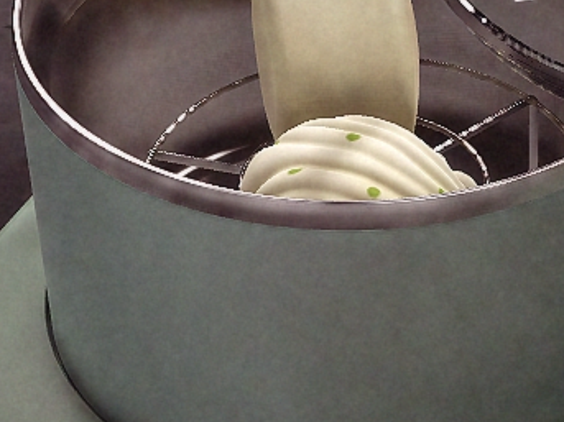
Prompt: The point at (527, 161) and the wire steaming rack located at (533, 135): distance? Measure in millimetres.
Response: 21

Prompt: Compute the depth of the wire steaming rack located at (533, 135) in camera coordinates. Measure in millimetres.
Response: 724

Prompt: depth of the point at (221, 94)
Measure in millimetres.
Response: 720

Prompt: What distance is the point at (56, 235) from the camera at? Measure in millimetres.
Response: 653

